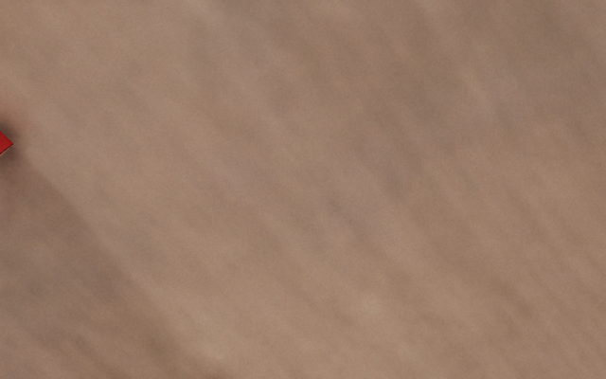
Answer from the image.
what depth is the spot at column 294, row 210 at
In centimeters, please. No need to be exact. Number only.
Answer: 17
Give me the depth of the spot at column 240, row 297. In centimeters, please. No need to be exact. Number only.
Answer: 19
Tell me the distance between the spot at column 307, row 270 and the spot at column 294, row 210. In centimeters, please. No need to be exact. Number only.
Answer: 2
From where this photo was taken, how far away is the spot at column 307, row 270 in centimeters? No need to be exact. Number only.
Answer: 18
How far does the camera sit from the spot at column 116, row 110 in centimeters? No need to be exact. Number only.
Answer: 16
